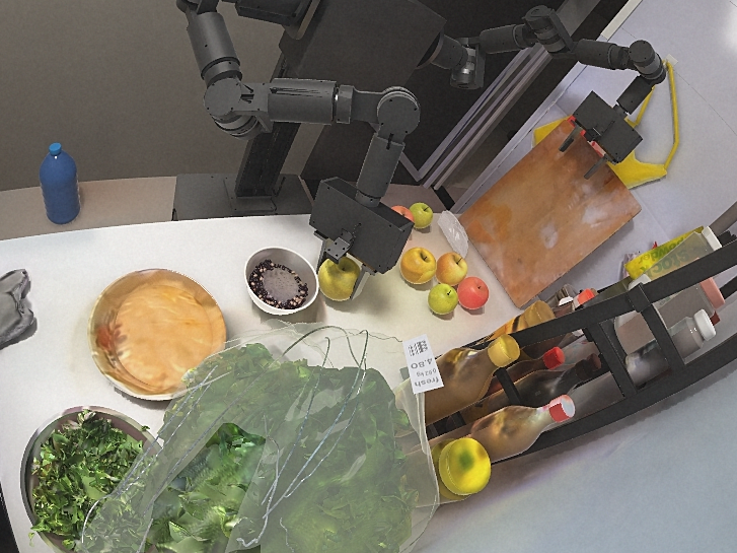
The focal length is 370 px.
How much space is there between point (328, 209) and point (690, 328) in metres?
0.523

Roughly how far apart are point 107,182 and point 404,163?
1789 mm

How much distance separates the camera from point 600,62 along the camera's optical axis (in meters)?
0.615

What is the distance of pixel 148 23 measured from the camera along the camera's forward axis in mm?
952

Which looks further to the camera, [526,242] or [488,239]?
[488,239]

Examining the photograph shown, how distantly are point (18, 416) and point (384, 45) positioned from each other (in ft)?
3.118

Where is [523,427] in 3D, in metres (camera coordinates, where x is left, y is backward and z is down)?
(-0.180, -0.373, 0.175)

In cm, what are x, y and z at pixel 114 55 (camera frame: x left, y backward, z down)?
(97.1, -97.5, -84.3)

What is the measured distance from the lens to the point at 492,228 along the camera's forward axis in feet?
3.185

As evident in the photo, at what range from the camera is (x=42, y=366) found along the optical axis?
348mm

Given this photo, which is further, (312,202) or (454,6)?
(312,202)

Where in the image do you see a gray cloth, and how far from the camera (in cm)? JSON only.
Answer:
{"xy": [0, 304], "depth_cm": 31.8}

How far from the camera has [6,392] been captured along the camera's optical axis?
0.298 m

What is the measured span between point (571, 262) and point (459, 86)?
0.606 metres

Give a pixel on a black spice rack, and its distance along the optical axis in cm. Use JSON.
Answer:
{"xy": [595, 319], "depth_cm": 35.3}

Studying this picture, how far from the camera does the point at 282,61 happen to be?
0.888m

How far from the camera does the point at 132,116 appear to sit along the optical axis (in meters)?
1.242

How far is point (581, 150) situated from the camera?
0.793 meters

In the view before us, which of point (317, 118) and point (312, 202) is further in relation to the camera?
point (312, 202)
